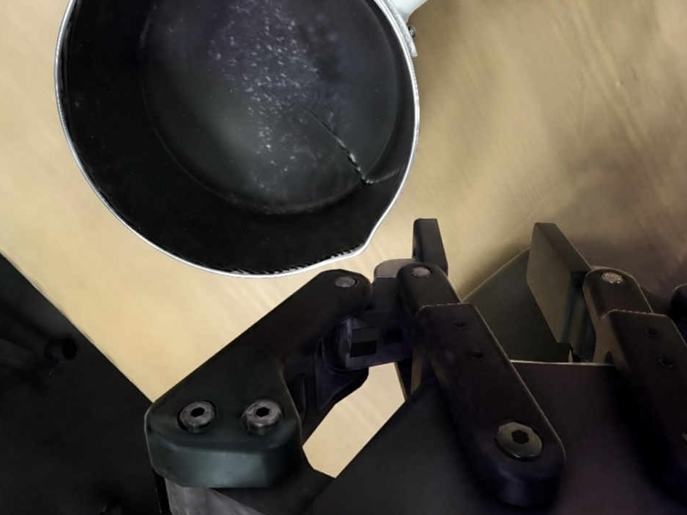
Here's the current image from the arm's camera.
Question: Fingertips: closer than 340 mm to the saucepan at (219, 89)? Return a boolean.
Answer: True

Question: Give the horizontal offset in the image from the fingertips to pixel (349, 235).
Answer: Left 52 mm.

Question: Quick check: fingertips to pixel (218, 72), along the approach axis, how far?
Answer: 148 mm.

